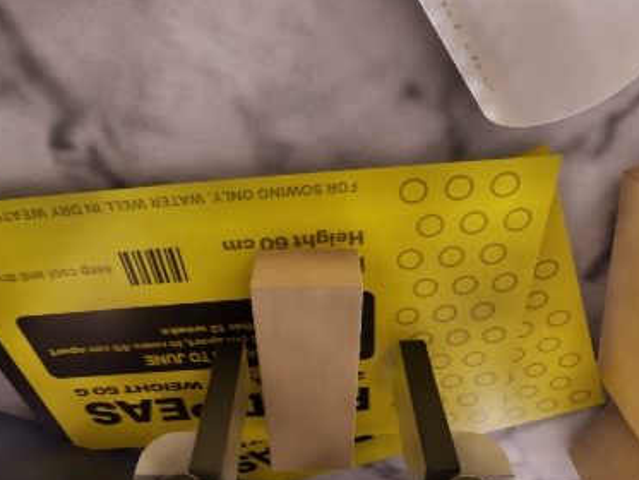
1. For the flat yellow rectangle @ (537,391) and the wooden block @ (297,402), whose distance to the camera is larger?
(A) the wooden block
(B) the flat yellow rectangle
B
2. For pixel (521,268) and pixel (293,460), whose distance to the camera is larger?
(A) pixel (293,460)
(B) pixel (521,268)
A
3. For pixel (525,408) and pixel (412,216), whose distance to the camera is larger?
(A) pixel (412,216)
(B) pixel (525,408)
B
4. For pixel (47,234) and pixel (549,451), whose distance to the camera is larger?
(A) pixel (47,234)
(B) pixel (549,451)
B
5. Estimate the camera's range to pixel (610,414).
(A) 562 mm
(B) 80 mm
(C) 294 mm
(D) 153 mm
D
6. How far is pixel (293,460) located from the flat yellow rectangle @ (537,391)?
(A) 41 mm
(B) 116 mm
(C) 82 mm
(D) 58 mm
C
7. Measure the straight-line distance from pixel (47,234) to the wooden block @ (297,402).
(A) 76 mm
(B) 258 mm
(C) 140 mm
A
